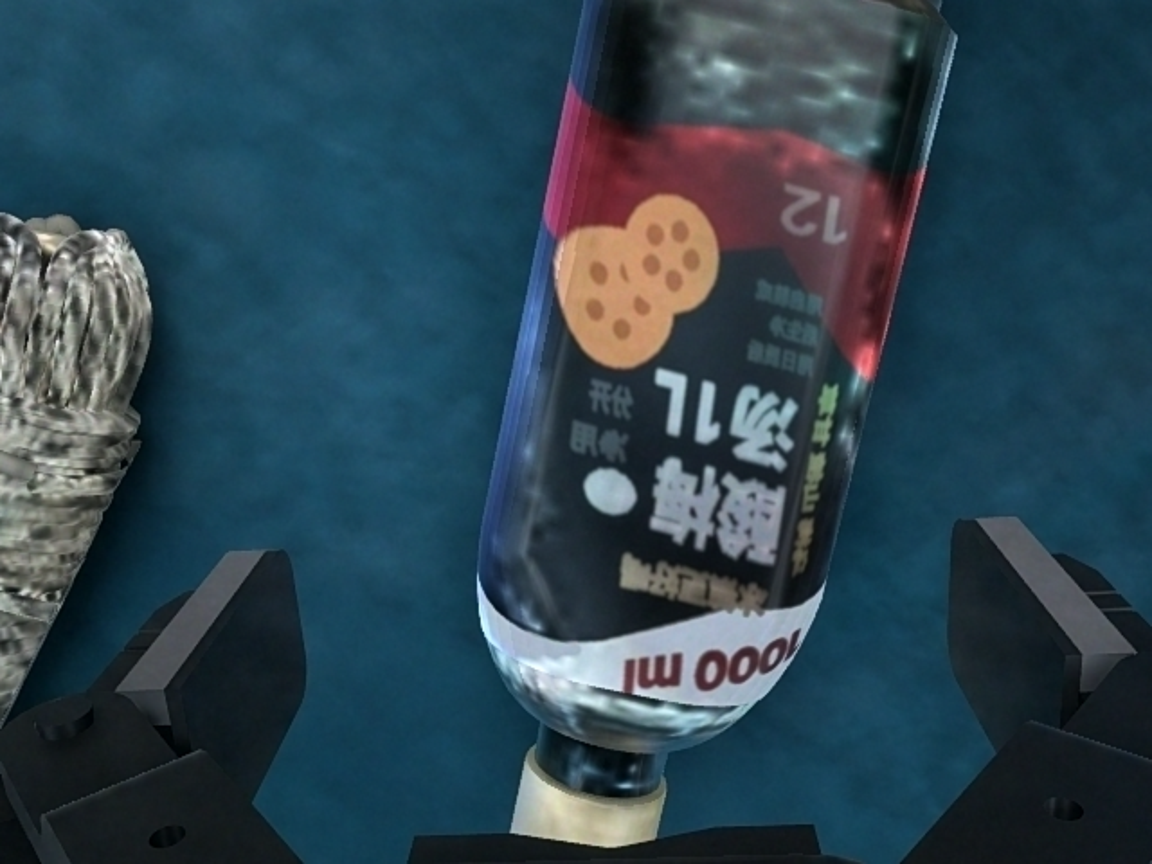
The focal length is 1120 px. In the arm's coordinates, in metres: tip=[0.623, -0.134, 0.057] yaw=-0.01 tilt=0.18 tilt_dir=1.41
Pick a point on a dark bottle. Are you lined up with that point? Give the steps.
Dark bottle: at (773, 234)
Where the gripper would land: (614, 514)
Error right in the picture ≈ 0.029 m
Error up in the picture ≈ 0.046 m
Picture right, in the arm's axes = (cos(yaw), sin(yaw)) = (cos(-0.01), sin(-0.01)) = (1.000, -0.010)
Picture up, in the arm's axes = (-sin(yaw), cos(yaw)) = (0.010, 1.000)
Move = error right × picture right + error up × picture up = 0.029 × (1.000, -0.010) + 0.046 × (0.010, 1.000) = (0.029, 0.046) m
Target = tip + move = (0.623, -0.134) + (0.029, 0.046) = (0.652, -0.088) m
Length of the move = √(0.029² + 0.046²) = 0.054 m
Lined up (within 0.02 m)? 0.054 ≥ 0.02, so no
